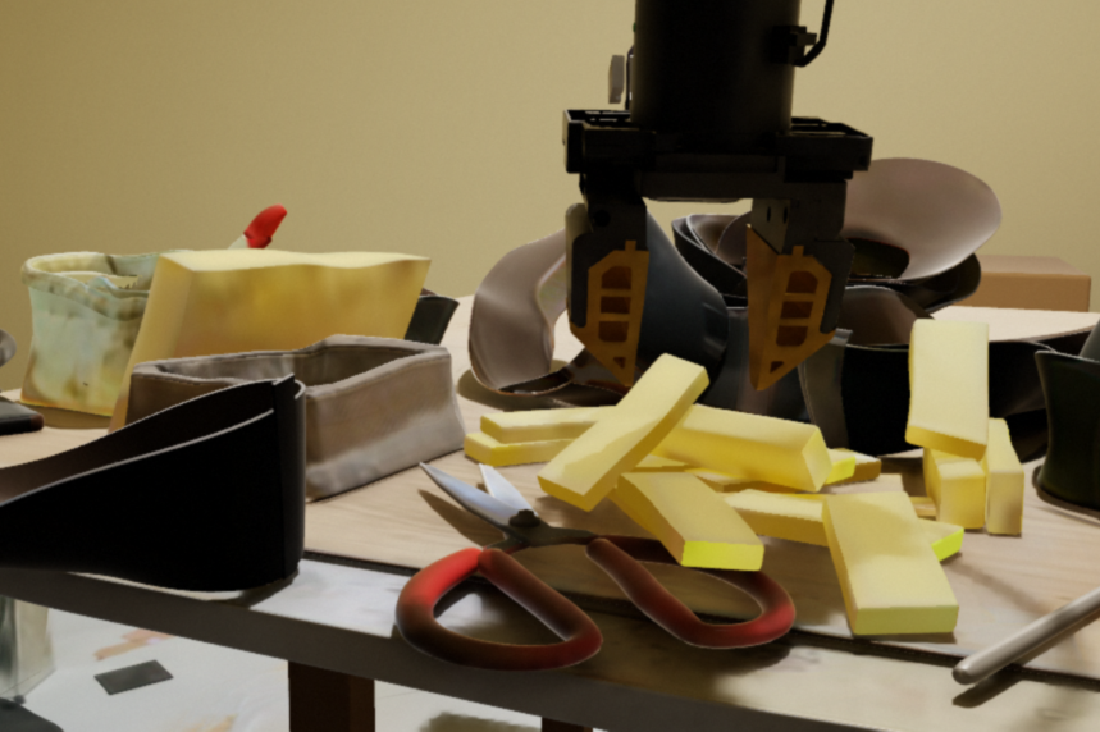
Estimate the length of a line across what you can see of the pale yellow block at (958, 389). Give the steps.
Actual span: about 3.3 cm
Edges: (910, 387), (988, 391)
Span in the image = sqrt((988 - 910)^2 + (391 - 387)^2) = 78 px
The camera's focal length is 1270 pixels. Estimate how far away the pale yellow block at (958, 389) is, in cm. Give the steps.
Distance = focal length * actual span / span in the image = 1270 * 3.3 / 78 = 53.7 cm
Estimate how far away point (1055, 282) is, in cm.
226.1
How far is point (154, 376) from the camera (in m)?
0.555
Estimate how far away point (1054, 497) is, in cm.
53.8
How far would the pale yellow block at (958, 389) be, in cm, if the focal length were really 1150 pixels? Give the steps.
Distance = focal length * actual span / span in the image = 1150 * 3.3 / 78 = 48.7 cm
